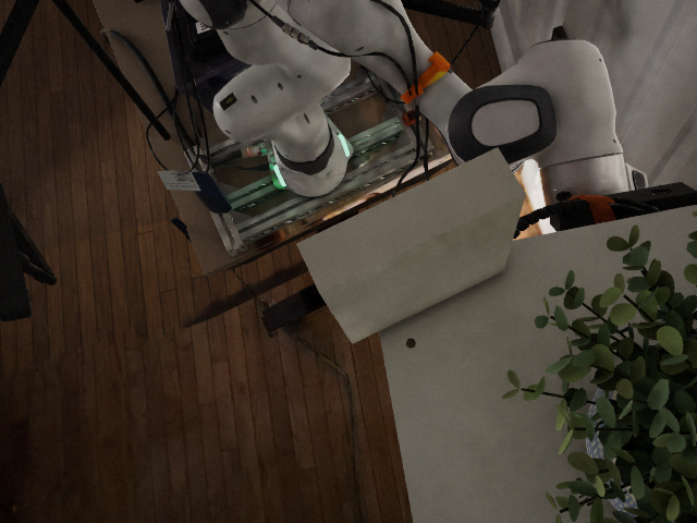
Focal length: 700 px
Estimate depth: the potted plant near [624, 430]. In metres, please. 0.383 meters
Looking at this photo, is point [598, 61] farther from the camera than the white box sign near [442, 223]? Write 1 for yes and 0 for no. 1
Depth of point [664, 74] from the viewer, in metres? 1.169 meters
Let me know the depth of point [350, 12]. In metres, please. 0.758 meters
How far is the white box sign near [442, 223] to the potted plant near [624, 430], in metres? 0.162 meters
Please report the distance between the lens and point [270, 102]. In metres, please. 1.154 meters
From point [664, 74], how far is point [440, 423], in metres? 0.865 meters
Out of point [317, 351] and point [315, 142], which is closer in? point [315, 142]
